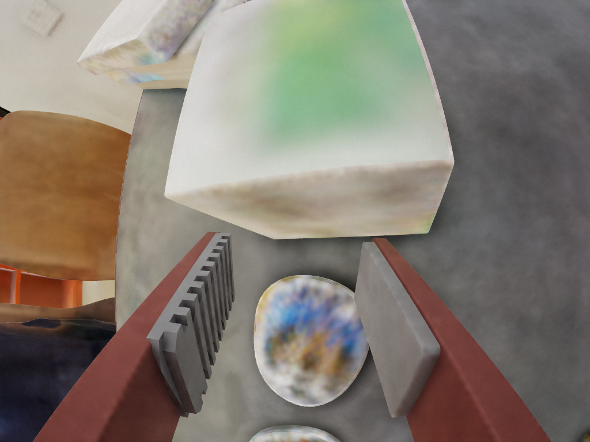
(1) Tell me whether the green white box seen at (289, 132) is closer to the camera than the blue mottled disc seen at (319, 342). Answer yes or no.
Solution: Yes.
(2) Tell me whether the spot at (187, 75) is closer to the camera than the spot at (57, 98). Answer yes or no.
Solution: Yes.
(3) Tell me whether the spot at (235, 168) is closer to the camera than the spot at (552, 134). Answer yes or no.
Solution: Yes.
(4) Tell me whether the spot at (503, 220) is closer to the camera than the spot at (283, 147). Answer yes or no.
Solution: No.
